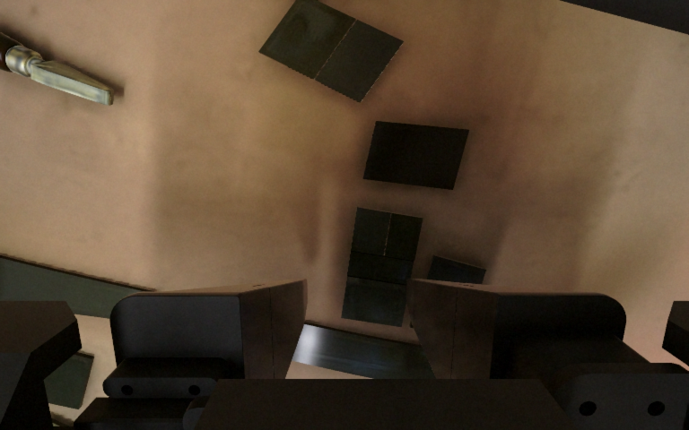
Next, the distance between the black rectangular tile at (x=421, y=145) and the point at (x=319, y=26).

2.5 inches

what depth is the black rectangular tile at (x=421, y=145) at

6.2 inches

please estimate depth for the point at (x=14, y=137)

6.3 inches

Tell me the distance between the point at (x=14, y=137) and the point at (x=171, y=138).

2.6 inches

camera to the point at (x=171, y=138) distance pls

6.3 inches

